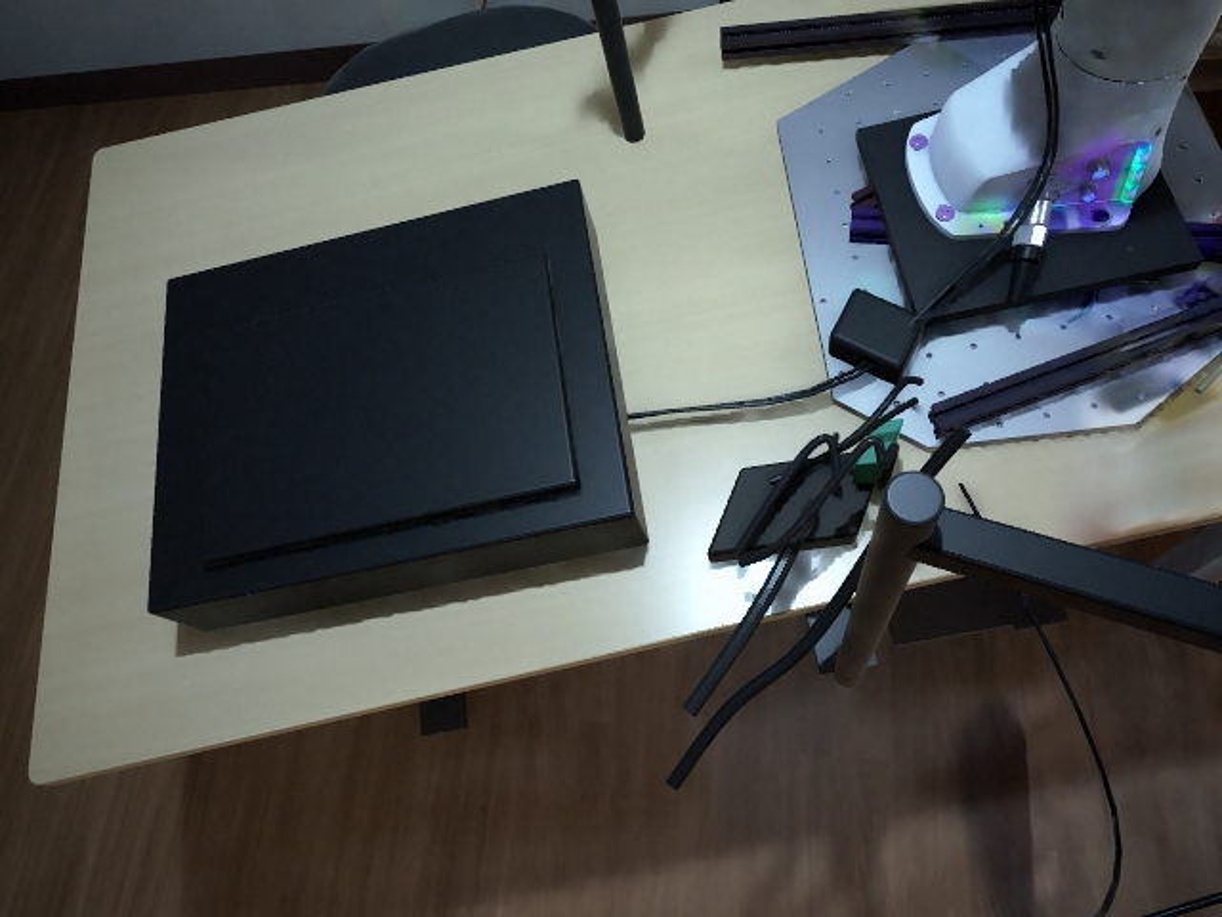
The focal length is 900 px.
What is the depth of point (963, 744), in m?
1.44
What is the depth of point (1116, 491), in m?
0.77
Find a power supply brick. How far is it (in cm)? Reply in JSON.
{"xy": [871, 319], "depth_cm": 81.6}
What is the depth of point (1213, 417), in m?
0.77
